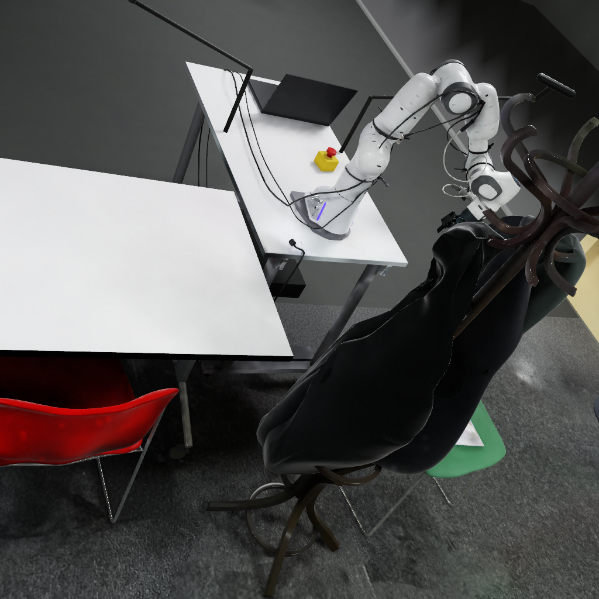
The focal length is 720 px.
[request] between the emergency stop button located at [324, 161] and the surface at [479, 99] which is further from camera
Format: JSON
[reply] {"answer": "emergency stop button located at [324, 161]"}
[request] between the laptop located at [328, 100] and the green chair located at [457, 457] which is further from camera
Format: JSON
[reply] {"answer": "laptop"}
[request] between the surface at [429, 238] and the dark coat stand located at [527, 251] which is further from camera
Format: JSON
[reply] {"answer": "surface at [429, 238]"}
